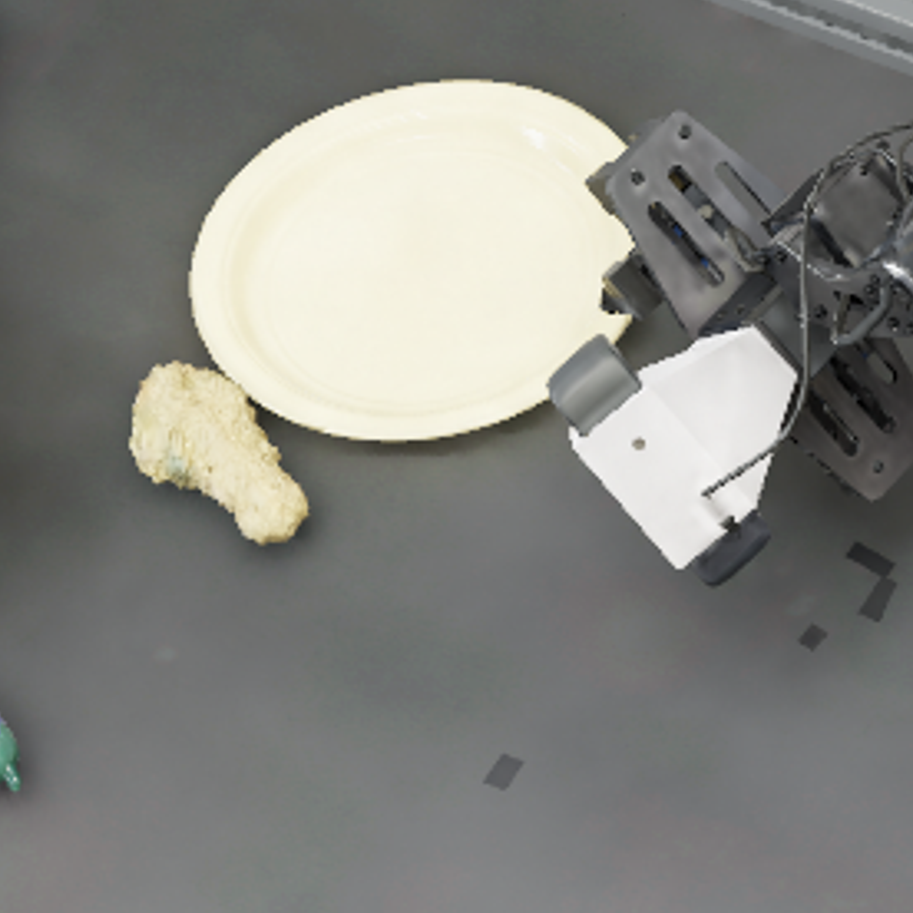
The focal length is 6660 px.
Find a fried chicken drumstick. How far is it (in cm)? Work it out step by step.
Pixel: (210, 415)
Endpoints: (137, 397), (307, 500)
Apparent size = √((307 − 137)² + (500 − 397)²) = 199 px
Real size ≈ 7.6 cm
Distance = focal length × real size ÷ apparent size = 6660 × 7.6 ÷ 199 = 254.4 cm
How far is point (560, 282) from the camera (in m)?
2.501
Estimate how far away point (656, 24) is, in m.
2.578
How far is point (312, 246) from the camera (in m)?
2.536
